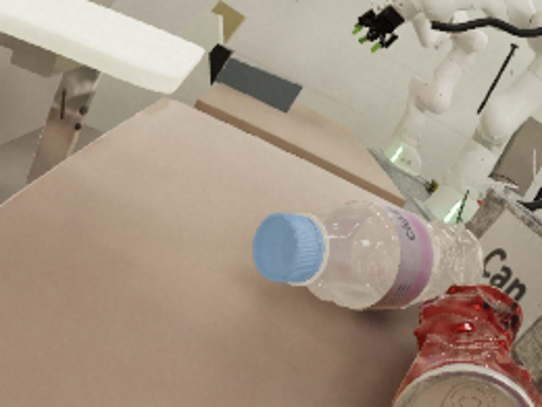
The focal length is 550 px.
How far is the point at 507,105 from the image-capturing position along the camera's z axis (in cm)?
143.7

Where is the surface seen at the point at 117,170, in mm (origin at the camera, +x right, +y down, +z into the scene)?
(-88, -20, 306)

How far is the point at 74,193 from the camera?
9.86 inches

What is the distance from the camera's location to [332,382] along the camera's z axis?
0.657 ft

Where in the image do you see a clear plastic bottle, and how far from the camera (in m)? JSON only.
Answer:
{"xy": [357, 245], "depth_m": 0.247}

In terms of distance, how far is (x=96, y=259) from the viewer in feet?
0.67

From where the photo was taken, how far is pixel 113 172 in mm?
300

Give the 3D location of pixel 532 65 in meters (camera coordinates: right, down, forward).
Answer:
(0.761, -0.421, 1.455)

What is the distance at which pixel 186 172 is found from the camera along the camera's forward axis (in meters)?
0.36

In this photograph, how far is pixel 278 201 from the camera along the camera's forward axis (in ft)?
1.31

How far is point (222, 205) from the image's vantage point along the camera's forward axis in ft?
1.09
